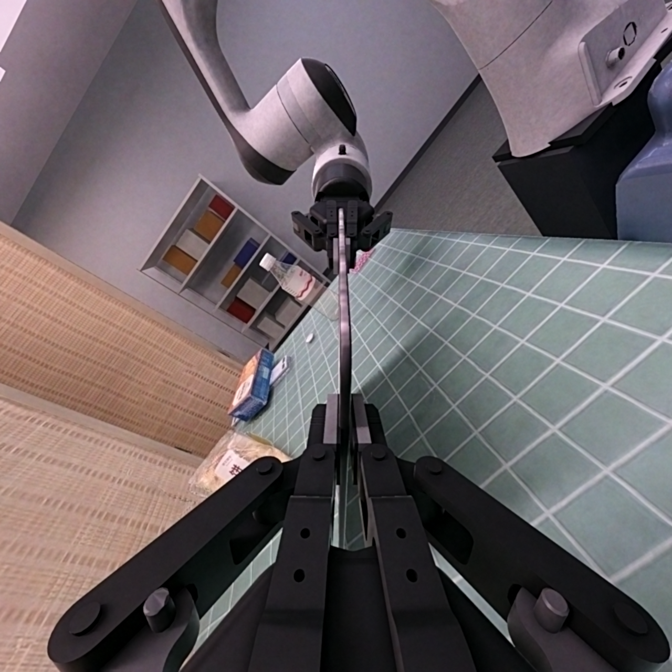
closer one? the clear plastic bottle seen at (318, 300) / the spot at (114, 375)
clear plastic bottle seen at (318, 300)
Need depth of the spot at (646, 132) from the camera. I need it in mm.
389
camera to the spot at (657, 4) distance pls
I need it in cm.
34.5
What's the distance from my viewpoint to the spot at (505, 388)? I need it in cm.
26.2
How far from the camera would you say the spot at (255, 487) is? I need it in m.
0.087
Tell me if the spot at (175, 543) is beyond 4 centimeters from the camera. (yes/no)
yes
